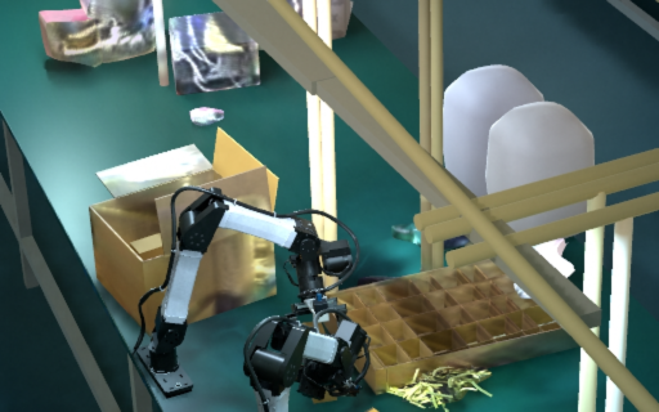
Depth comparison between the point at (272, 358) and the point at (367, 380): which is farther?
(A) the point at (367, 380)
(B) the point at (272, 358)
A
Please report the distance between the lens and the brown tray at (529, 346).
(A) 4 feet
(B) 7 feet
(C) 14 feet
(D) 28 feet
C
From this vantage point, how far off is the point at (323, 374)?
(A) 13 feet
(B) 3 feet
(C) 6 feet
A
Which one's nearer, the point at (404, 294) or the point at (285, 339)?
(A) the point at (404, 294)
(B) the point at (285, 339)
B
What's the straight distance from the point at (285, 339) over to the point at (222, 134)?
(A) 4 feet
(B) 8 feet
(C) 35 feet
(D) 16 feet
A
